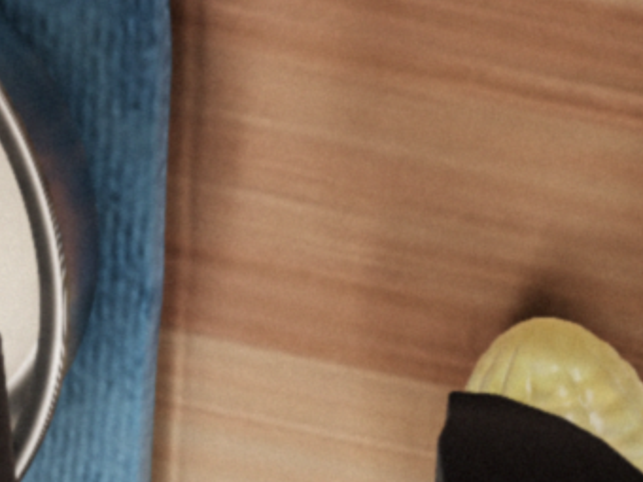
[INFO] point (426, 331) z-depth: 15 cm
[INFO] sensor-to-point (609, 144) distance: 14 cm
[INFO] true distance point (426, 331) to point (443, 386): 1 cm
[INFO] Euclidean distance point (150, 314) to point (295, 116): 4 cm
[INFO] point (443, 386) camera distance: 15 cm
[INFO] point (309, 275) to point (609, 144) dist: 5 cm
